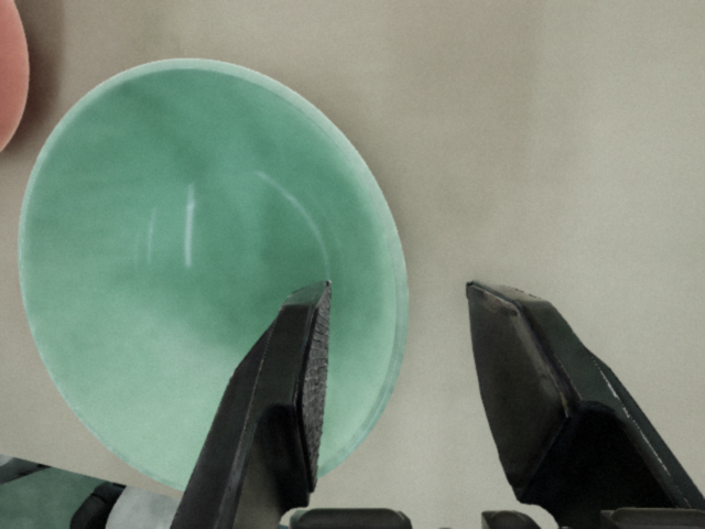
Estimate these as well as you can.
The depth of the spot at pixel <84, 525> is 370 millimeters.
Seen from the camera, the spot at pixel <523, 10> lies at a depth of 127 millimeters.
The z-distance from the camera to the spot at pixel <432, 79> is 138 millimeters.
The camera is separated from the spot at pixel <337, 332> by 150 millimeters.
